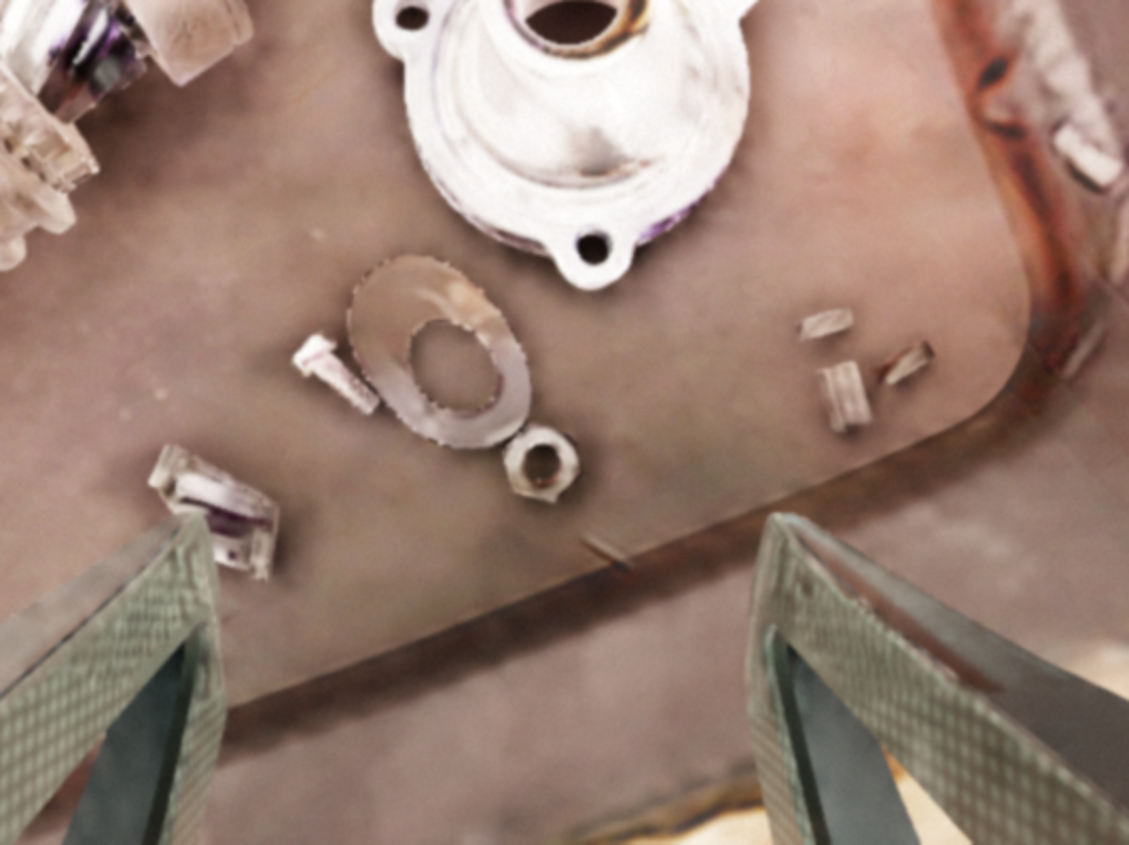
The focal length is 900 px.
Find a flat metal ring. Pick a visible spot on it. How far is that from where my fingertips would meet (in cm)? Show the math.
Where the fingertips would meet: at (479, 565), depth ≈ 9.9 cm
Flat metal ring: at (418, 291), depth ≈ 21.6 cm
Ahead = object depth − fingertip depth = 21.6 − 9.9 = 11.7 cm
Right of the fingertips ≈ -1.3 cm
Down from the fingertips ≈ -4.7 cm
Total distance = √(ahead² + right² + down²) = √(11.7² + (-1.3)² + (-4.7)²) = 12.7 cm
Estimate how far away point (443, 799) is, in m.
0.150
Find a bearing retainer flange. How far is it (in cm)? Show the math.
Location: (511, 155)
Edge pixels: (415, 144), (737, 144)
Span in pixels = 737 − 415 = 322 px
Actual span ≈ 7.4 cm
Distance = focal length × actual span / span in pixels = 900 × 7.4 / 322 = 20.7 cm
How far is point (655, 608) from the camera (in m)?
0.207
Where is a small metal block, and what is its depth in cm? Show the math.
Location: (234, 502)
Edge pixels: (151, 476), (275, 547)
Span in pixels = √((275 − 151)² + (547 − 476)²) = 143 px
Actual span ≈ 3.3 cm
Distance = focal length × actual span / span in pixels = 900 × 3.3 / 143 = 20.8 cm
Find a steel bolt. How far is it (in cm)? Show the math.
Location: (352, 388)
Edge pixels: (304, 345), (370, 411)
Span in pixels = √((370 − 304)² + (411 − 345)²) = 93 px
Actual span ≈ 2.2 cm
Distance = focal length × actual span / span in pixels = 900 × 2.2 / 93 = 21.3 cm
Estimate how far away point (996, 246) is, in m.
0.220
